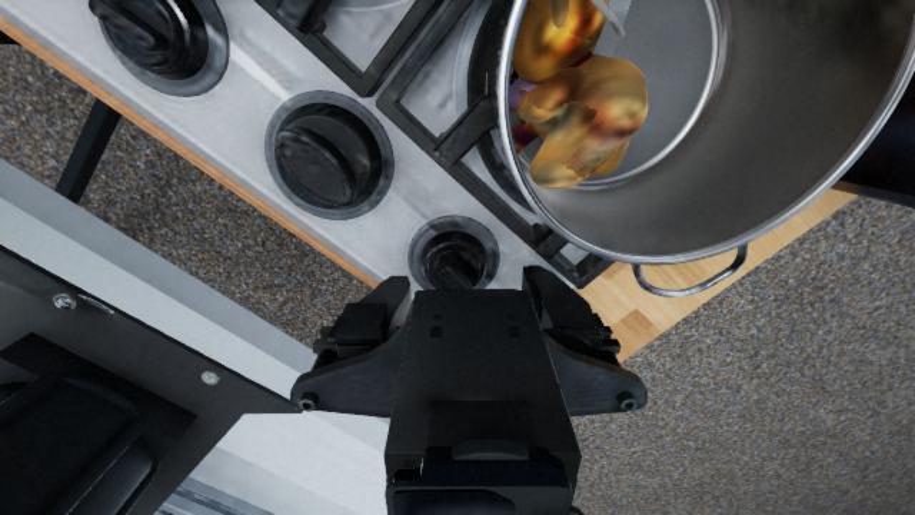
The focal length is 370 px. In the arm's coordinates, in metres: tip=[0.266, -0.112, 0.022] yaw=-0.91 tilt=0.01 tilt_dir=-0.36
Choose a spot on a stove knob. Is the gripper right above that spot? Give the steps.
Stove knob: pixel (453, 263)
Spot straight below the gripper: (465, 263)
Error right in the image ≈ -0.006 m
Error up in the image ≈ -0.001 m
Image right, in the arm's axes = (cos(yaw), sin(yaw)) = (cos(-0.91), sin(-0.91)) = (0.614, -0.790)
Image up, in the arm's axes = (-sin(yaw), cos(yaw)) = (0.790, 0.614)
Move = error right · image right + error up · image up = -0.006 · (0.614, -0.790) + (-0.001) · (0.790, 0.614) = (-0.004, 0.004) m
Goal = tip + move = (0.266, -0.112) + (-0.004, 0.004) = (0.262, -0.108) m
Length of the move = √((-0.004)² + 0.004²) = 0.006 m
Lined up (within 0.02 m)? 0.006 < 0.02, so yes
